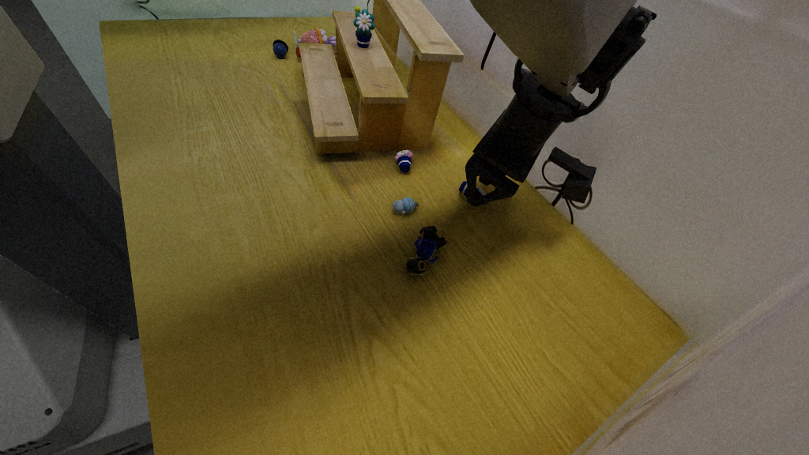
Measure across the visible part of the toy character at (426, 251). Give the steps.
Actual size ≈ 6.2 cm
Edge pixels: (417, 274), (436, 228)
Size in pixels = √((436 - 417)² + (274 - 228)²) = 50 px
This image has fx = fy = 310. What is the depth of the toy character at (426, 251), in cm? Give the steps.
Distance from the camera = focal length × actual size / size in pixels = 310 × 6.2 / 50 = 38.4 cm
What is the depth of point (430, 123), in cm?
48.2
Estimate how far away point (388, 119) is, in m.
0.455
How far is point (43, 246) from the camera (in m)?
0.441
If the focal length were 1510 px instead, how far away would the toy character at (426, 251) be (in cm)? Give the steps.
Distance from the camera = focal length × actual size / size in pixels = 1510 × 6.2 / 50 = 187.2 cm
